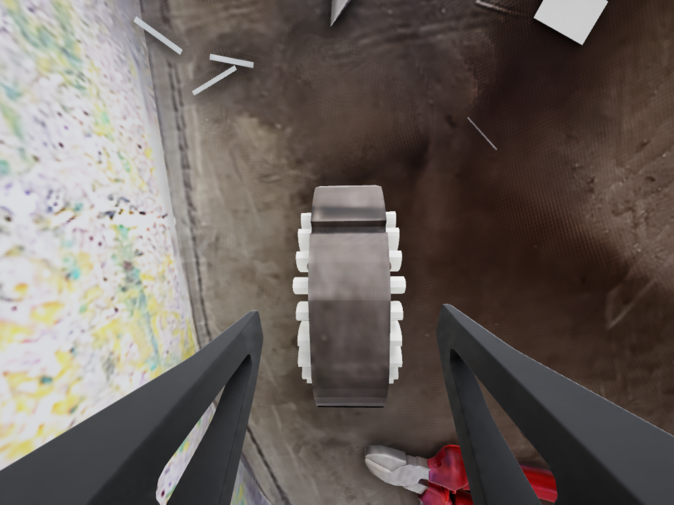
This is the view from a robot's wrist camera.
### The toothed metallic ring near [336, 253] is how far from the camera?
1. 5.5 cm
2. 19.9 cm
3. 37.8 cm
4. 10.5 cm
4. 10.5 cm

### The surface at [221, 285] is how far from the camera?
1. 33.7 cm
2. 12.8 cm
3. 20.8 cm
3. 20.8 cm

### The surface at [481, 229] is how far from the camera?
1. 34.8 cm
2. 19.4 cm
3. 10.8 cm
2. 19.4 cm

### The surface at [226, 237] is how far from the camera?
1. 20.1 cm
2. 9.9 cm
1. 20.1 cm

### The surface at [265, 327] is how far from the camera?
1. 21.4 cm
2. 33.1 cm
1. 21.4 cm

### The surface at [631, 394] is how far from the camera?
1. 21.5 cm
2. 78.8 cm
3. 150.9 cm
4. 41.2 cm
1. 21.5 cm

